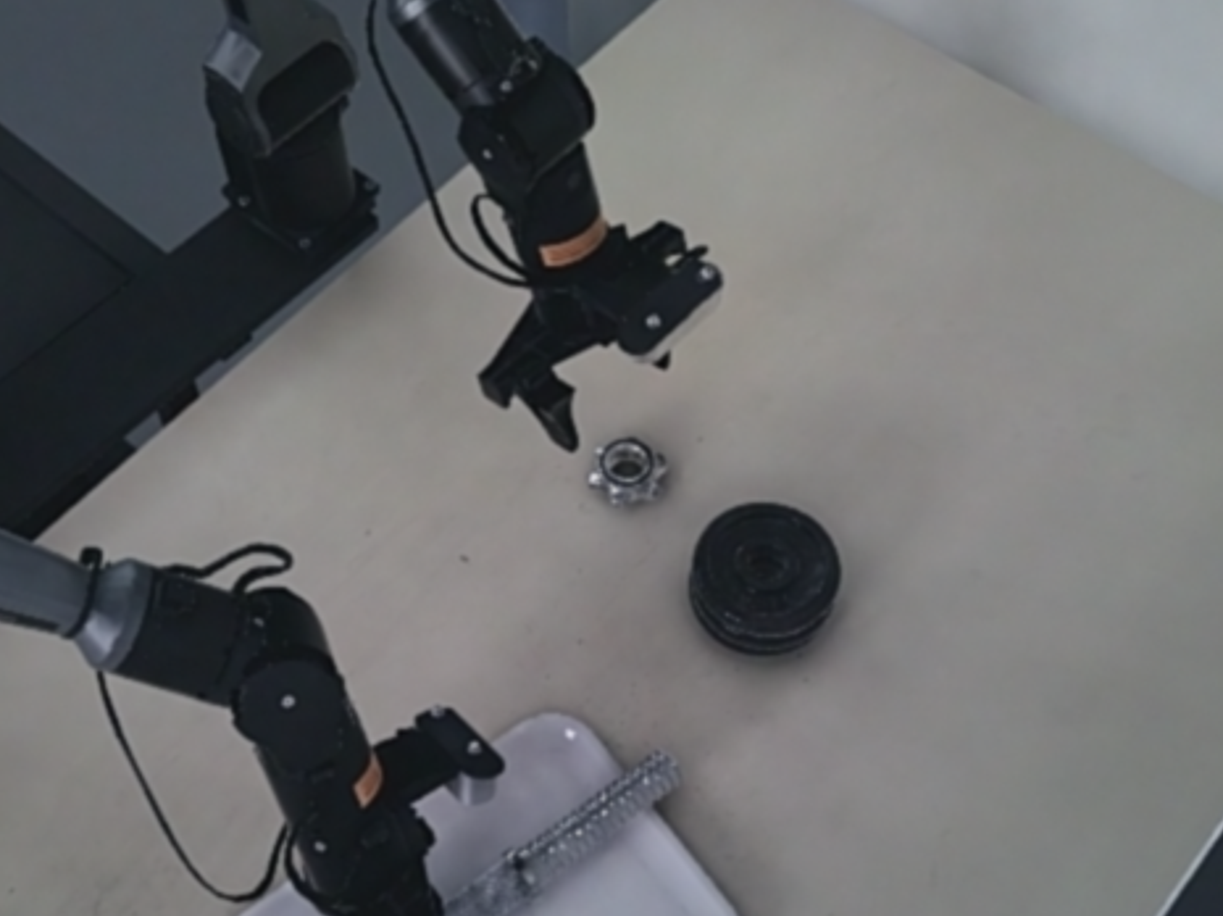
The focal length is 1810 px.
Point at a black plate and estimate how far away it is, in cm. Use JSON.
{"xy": [756, 609], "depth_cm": 113.8}
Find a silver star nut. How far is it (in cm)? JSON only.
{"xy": [650, 464], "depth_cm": 123.5}
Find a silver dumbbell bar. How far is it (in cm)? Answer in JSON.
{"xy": [603, 817], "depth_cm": 106.8}
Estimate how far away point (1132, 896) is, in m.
1.05
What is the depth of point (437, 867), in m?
1.09
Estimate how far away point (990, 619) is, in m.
1.17
